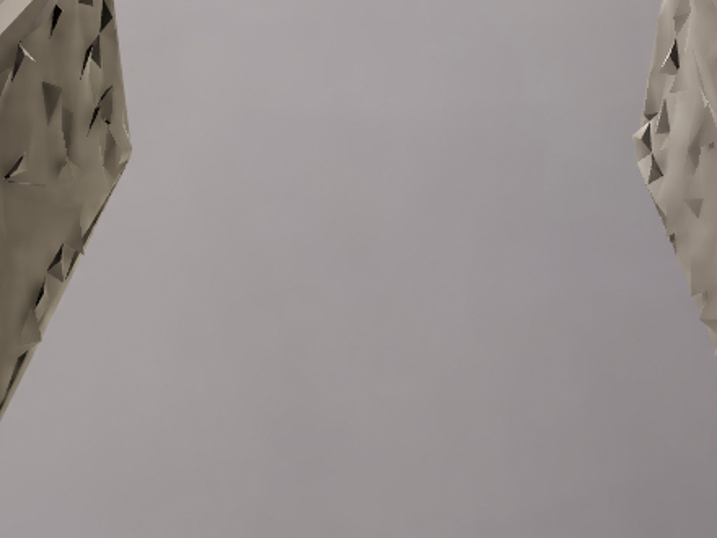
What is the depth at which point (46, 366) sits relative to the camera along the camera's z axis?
0.266 meters

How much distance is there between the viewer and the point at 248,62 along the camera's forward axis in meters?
0.261

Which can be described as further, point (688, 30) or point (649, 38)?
point (649, 38)

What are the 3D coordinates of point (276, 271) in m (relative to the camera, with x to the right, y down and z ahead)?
(-0.022, 0.000, 0.265)

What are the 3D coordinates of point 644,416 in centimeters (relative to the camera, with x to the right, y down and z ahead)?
(7.6, 3.9, 26.8)

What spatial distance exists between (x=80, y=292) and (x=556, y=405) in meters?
0.129

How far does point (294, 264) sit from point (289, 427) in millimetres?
43

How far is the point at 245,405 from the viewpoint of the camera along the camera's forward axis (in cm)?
26.7

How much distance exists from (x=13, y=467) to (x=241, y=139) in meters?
0.104

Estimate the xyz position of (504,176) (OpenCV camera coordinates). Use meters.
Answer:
(0.039, -0.024, 0.263)

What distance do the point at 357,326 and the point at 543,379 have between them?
0.051 m

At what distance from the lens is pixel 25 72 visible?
0.220ft

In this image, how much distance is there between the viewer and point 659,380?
0.877ft

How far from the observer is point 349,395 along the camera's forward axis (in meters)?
0.267

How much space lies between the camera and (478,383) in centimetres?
26.7

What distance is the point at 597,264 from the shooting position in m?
0.265

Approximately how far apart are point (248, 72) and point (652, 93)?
0.185 meters

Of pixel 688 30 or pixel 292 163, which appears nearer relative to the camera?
pixel 688 30

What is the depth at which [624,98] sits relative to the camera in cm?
26.2
